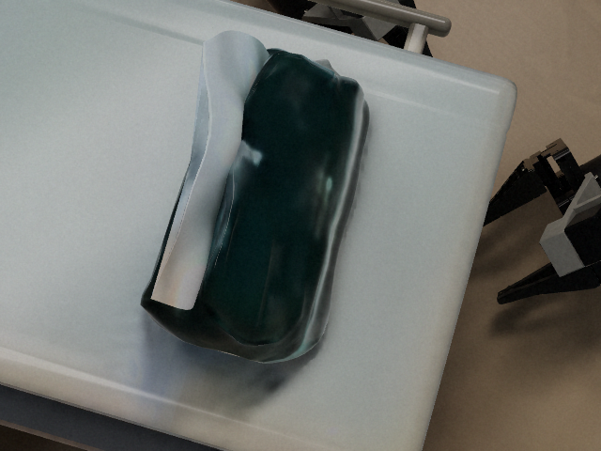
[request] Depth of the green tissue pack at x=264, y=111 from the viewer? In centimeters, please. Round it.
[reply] 72
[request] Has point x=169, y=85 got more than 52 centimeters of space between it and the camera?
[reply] Yes
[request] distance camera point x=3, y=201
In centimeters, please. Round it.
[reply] 79
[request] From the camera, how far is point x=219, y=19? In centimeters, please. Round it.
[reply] 81
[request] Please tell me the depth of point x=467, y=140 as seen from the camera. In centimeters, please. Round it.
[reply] 80
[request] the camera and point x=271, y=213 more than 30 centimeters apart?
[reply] Yes
